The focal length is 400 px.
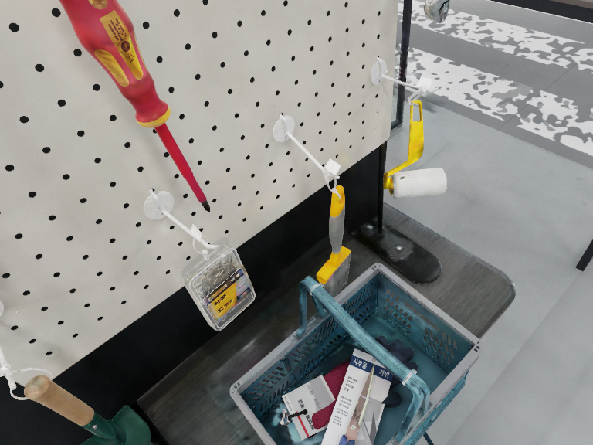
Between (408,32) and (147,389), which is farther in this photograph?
(408,32)

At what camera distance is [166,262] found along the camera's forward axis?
0.486 metres

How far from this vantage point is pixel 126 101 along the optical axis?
0.357 meters

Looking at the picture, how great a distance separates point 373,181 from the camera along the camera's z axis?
32.27 inches

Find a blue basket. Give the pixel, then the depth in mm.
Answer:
[415, 390], 410 mm

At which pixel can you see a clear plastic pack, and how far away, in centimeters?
[230, 292], 46.8 centimeters

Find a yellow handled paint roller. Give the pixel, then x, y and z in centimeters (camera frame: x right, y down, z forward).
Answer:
(437, 185), at (22.0, -5.7, 62.2)

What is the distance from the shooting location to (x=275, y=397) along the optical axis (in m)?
0.644

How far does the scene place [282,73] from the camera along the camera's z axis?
455 millimetres

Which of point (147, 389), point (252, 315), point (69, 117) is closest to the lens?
point (69, 117)

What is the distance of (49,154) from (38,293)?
0.470ft

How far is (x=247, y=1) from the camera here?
0.383 m

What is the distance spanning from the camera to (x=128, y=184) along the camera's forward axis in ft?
1.311

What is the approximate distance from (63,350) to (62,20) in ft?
1.104

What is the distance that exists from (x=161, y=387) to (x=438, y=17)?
70.3cm

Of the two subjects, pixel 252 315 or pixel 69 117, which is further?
pixel 252 315

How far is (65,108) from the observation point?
32.9cm

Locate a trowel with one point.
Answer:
(81, 414)

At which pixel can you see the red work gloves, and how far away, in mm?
(313, 405), 639 mm

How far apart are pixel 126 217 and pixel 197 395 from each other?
0.412 meters

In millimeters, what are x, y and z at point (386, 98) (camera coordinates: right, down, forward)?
(138, -189, 613)

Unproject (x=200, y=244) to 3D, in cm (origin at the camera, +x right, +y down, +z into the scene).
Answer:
(-11.9, 2.7, 50.8)
